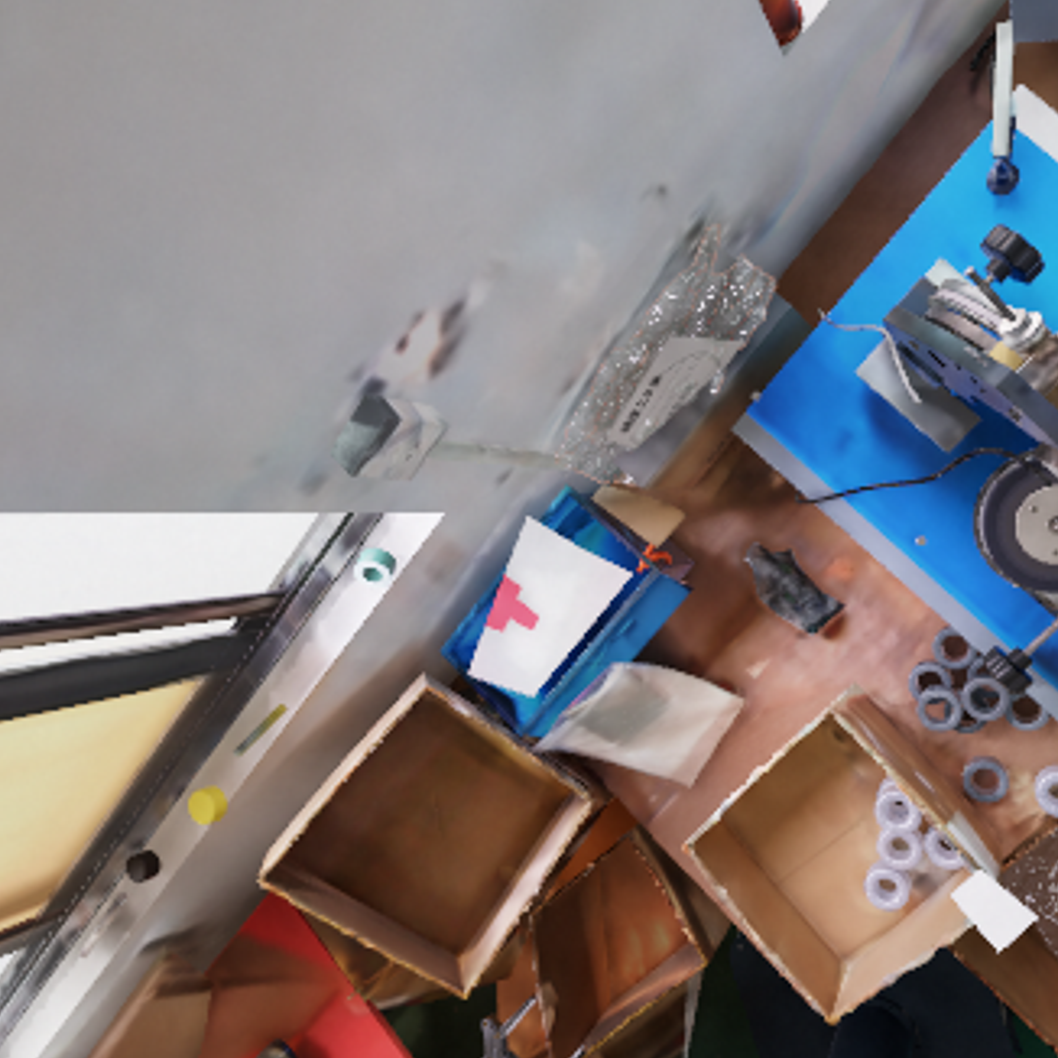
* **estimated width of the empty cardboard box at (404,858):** 337 millimeters.
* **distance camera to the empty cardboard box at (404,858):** 1315 millimeters.
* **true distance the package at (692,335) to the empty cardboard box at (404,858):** 873 millimeters.
